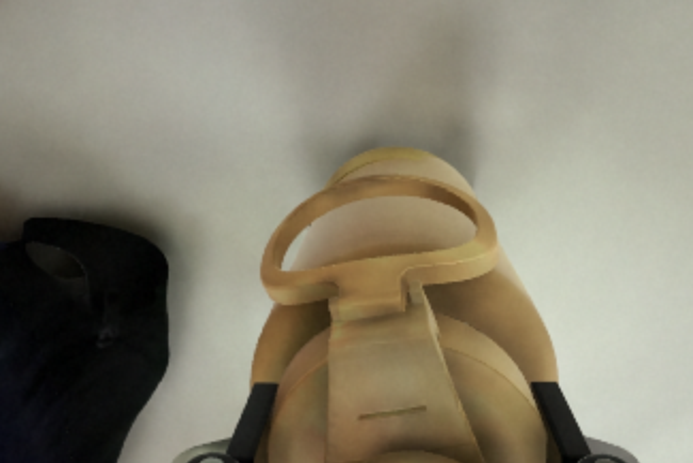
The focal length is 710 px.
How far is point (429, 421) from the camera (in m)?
0.16
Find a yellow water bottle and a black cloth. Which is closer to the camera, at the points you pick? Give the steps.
Yellow water bottle: at (450, 350), depth ≈ 16.2 cm
Black cloth: at (103, 314), depth ≈ 40.0 cm
Depths: 16.2 < 40.0
Closer: yellow water bottle
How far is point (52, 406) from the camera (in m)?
0.39
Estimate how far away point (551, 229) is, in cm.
42.5
